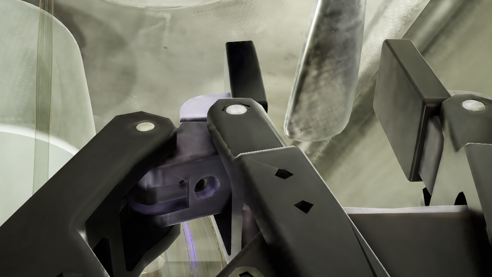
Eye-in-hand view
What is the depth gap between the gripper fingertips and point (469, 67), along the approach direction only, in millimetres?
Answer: 71 millimetres
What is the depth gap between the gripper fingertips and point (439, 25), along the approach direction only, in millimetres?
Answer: 92 millimetres
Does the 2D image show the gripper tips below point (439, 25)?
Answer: yes
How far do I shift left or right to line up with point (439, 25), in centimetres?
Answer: right by 7.0 centimetres
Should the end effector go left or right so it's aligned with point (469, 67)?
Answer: right
